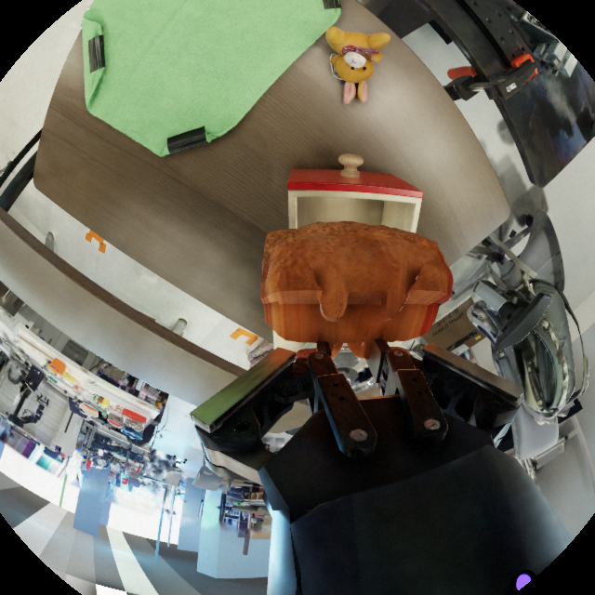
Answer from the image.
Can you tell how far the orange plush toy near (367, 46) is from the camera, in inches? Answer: 5.6
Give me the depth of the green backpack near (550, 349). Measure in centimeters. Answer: 48.5
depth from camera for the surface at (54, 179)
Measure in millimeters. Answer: 230
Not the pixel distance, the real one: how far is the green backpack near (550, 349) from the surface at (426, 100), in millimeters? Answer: 794
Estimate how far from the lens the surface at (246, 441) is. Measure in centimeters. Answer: 7.1
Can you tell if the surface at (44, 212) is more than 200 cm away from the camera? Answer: no
